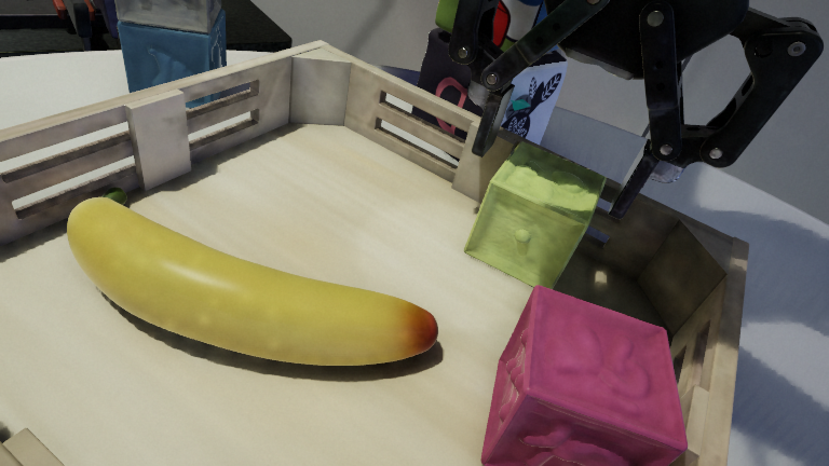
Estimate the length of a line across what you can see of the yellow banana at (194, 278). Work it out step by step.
Actual size: about 14.7 cm
Edges: (67, 228), (400, 360)
Size in the image = sqrt((400 - 67)^2 + (360 - 228)^2) = 358 px
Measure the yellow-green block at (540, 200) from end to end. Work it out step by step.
Actual size: about 7.4 cm
Edges: (509, 275), (559, 157)
Size in the image = sqrt((559 - 509)^2 + (275 - 157)^2) = 128 px
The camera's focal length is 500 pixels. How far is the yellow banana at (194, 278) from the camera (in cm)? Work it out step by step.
Distance from the camera = focal length * actual size / size in the image = 500 * 14.7 / 358 = 20.5 cm
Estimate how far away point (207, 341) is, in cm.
19.6
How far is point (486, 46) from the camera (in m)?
0.24
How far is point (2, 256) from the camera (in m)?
0.22
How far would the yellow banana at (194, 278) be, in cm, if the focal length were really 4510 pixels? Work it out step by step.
Distance from the camera = focal length * actual size / size in the image = 4510 * 14.7 / 358 = 185.2 cm
